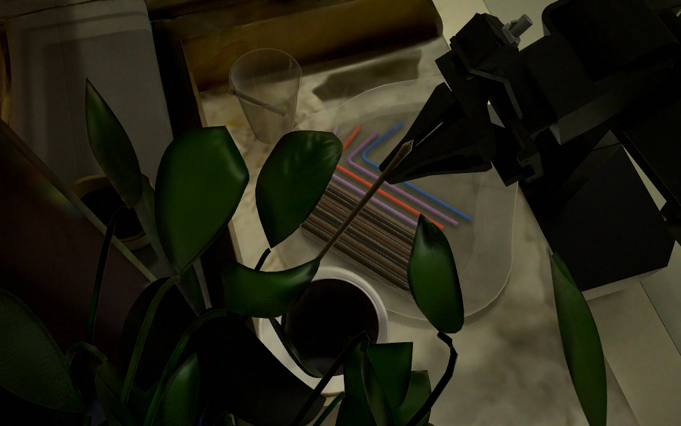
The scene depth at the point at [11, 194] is 20.9 cm.
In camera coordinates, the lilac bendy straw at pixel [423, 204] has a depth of 77.3 cm.
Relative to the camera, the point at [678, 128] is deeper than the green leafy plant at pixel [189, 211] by 15.1 cm.
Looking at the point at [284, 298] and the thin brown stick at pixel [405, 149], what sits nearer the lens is the point at [284, 298].
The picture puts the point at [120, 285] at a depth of 32.2 cm.
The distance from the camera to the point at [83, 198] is 55.0 cm.
